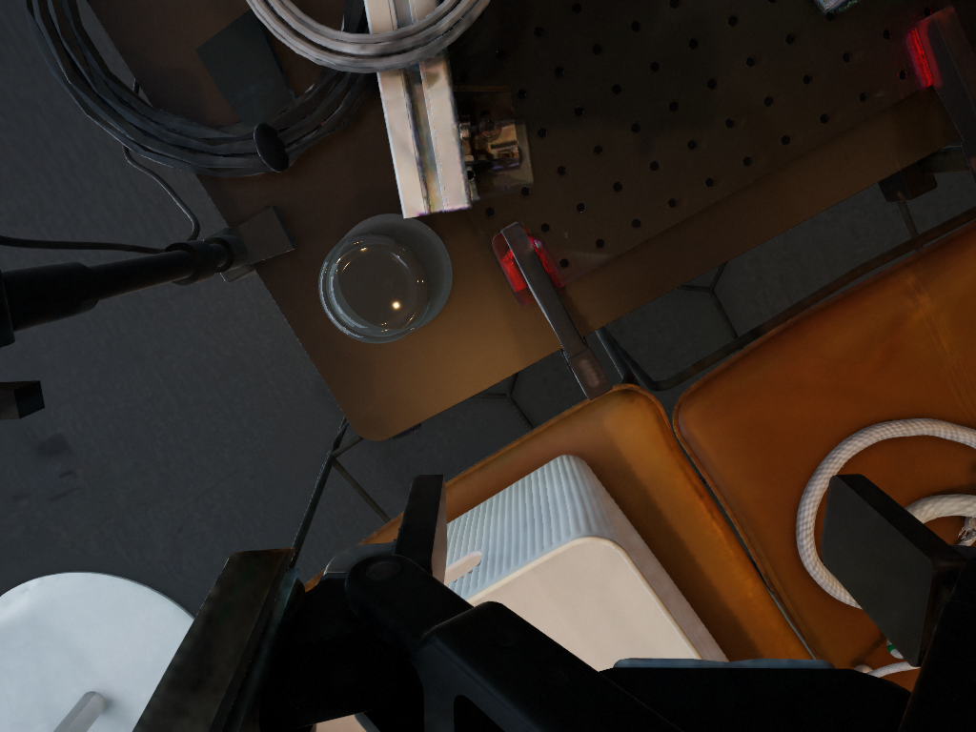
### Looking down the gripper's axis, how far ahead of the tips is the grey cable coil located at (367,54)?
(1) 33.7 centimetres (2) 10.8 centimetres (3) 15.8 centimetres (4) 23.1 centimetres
4

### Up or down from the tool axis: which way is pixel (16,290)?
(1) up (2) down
1

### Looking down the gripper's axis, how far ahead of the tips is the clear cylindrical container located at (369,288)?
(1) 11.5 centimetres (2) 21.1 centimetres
2

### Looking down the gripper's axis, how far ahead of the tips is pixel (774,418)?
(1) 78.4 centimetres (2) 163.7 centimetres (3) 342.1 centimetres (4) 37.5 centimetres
4

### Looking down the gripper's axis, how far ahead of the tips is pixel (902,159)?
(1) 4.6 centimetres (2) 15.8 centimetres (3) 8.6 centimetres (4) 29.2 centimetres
4

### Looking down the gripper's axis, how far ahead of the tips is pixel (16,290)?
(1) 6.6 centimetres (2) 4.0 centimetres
1

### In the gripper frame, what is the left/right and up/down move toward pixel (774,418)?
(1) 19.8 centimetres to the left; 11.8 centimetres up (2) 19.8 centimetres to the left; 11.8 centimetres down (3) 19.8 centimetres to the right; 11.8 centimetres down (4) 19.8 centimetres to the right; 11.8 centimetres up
3

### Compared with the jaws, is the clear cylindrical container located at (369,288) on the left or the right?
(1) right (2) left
2

